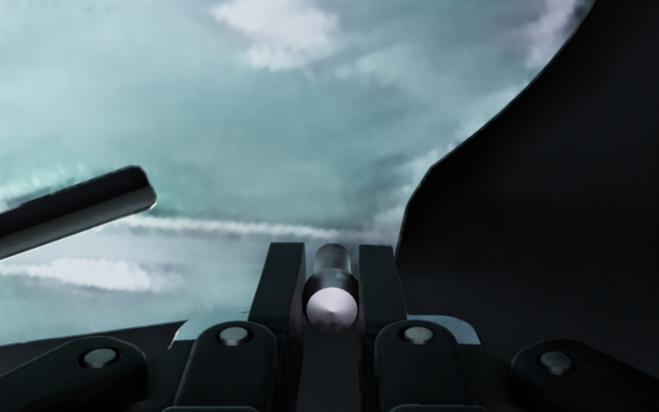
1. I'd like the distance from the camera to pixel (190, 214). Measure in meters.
It's roughly 0.155m from the lens.
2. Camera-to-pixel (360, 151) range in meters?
Roughly 0.150m.
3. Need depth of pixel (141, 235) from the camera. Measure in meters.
Looks like 0.157m.
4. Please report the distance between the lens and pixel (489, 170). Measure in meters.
The camera is 0.174m from pixel (489, 170).
